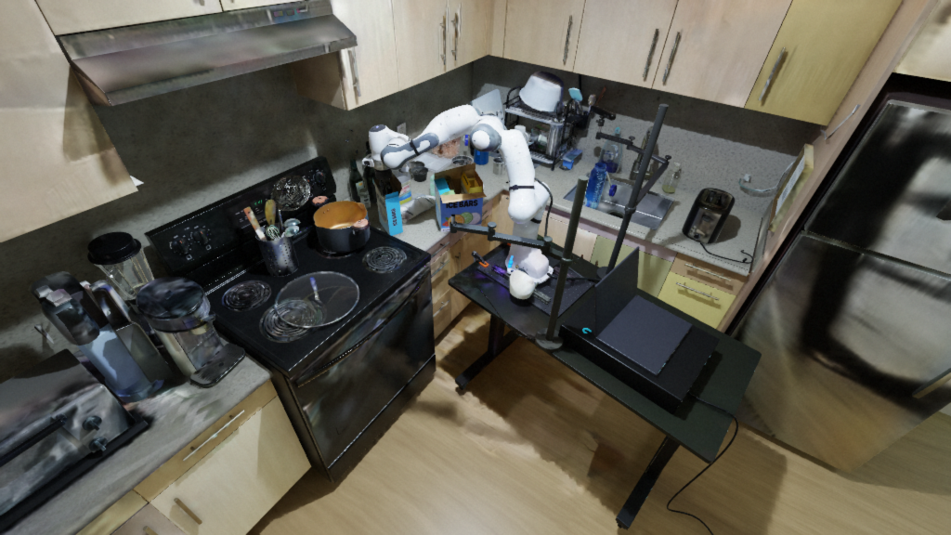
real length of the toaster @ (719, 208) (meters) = 0.29
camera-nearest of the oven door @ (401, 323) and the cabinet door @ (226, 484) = cabinet door
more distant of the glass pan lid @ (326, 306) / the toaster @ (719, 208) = toaster
